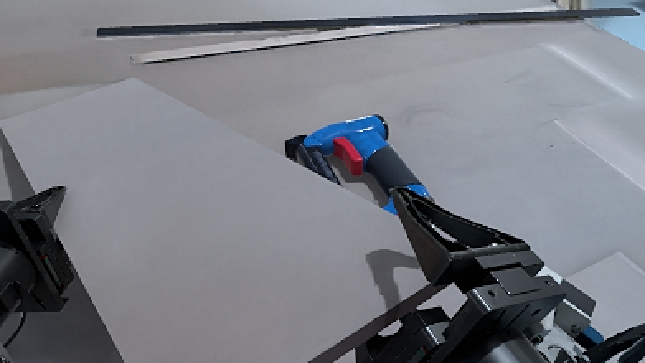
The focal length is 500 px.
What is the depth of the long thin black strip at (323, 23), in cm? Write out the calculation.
Real span ≈ 105.0 cm
Edges: (97, 32), (636, 11)
Apparent span = √((636 - 97)² + (32 - 11)²) = 539 px
Depth = focal length · real span / apparent span = 500 · 105.0 / 539 = 97.4 cm
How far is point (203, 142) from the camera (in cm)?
50.0
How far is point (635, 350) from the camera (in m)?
0.181
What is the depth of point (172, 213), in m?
0.396
